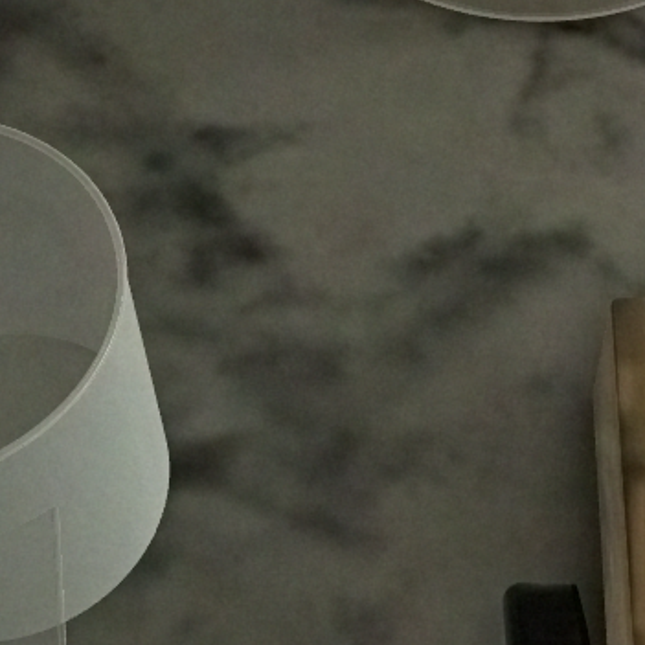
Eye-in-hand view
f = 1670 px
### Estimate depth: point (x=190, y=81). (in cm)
Around 25.6 cm.

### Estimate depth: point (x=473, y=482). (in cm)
Around 22.0 cm.

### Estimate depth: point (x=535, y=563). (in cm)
Around 21.3 cm.

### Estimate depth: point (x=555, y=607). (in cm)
Around 15.5 cm.

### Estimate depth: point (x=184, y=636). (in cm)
Around 21.1 cm.

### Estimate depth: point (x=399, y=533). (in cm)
Around 21.6 cm.

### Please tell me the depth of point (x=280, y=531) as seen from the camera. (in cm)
About 21.7 cm.

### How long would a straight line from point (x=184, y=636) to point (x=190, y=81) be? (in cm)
The distance is about 8.8 cm.

